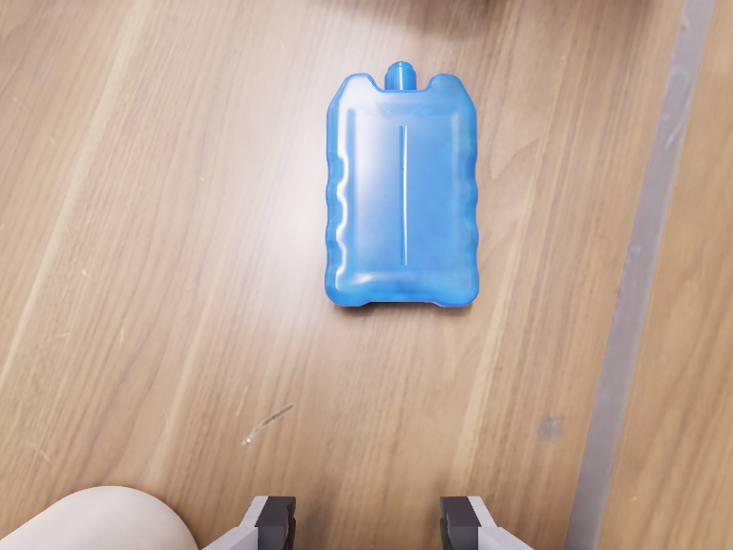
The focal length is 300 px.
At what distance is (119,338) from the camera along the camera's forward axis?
186mm

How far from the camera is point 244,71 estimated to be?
196mm

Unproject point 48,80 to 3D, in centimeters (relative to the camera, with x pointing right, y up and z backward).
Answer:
(-20.7, 12.7, -19.6)

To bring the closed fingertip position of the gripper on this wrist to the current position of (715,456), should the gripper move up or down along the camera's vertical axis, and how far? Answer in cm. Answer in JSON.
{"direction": "down", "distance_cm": 2.0}

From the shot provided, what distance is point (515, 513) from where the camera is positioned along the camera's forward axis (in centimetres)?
18.1

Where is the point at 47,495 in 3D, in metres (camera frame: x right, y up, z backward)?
(-0.192, -0.133, -0.181)

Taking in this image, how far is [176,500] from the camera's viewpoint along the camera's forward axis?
0.181m

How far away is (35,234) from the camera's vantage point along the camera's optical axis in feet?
0.623

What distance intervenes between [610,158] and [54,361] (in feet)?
1.222

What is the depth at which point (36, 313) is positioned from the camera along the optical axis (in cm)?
18.7

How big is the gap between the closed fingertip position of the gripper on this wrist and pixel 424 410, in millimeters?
78

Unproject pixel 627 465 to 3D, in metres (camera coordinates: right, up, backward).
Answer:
(0.159, -0.116, -0.183)

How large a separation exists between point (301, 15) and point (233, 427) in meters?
0.267

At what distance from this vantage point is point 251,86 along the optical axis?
196 millimetres

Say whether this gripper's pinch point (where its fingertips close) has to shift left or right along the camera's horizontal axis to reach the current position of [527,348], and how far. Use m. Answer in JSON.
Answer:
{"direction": "right", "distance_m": 0.099}

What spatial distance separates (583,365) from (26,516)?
1.149 ft

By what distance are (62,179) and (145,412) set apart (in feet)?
0.515

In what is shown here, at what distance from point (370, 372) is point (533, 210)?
14.5 centimetres

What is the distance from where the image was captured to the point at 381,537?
18.0 centimetres

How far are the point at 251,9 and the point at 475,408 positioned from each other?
0.968 ft

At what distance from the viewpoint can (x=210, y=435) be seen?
0.601 ft

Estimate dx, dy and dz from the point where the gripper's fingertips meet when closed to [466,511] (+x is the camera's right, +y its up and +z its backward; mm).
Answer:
(34, 9, 12)
